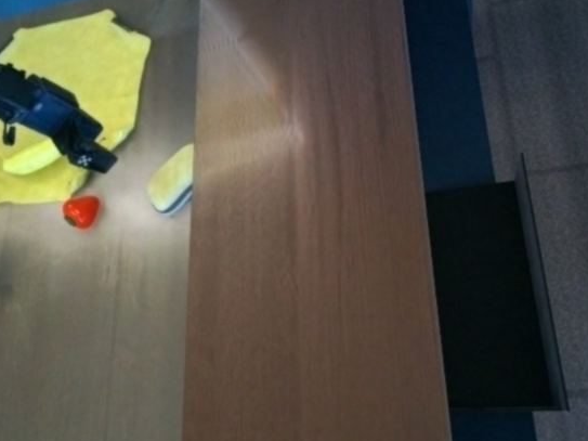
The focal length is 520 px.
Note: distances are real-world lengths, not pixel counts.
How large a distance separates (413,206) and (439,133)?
0.191 meters

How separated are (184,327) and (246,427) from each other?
0.615 ft

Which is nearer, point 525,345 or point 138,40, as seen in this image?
point 525,345

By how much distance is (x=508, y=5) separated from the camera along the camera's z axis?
54.92 inches

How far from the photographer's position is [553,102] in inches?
50.39

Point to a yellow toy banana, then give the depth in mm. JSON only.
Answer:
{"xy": [46, 156], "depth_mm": 693}

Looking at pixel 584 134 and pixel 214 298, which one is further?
pixel 584 134

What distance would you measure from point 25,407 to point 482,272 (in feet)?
1.790

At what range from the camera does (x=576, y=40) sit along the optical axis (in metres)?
1.309

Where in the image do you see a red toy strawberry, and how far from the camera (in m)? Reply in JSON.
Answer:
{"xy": [81, 213], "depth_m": 0.635}

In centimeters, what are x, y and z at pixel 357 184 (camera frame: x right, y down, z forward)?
(5.6, -3.1, 45.6)

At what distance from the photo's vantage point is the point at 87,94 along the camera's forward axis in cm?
73.7

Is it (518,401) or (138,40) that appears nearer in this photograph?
(518,401)

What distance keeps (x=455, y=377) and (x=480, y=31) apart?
1.158m

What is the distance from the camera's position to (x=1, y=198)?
0.723 m

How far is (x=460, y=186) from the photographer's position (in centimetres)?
56.6

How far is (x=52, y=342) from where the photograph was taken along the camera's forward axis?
0.630m

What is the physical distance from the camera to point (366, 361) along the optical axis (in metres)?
0.409

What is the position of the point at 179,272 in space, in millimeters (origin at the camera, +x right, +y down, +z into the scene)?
(-134, 61, 606)
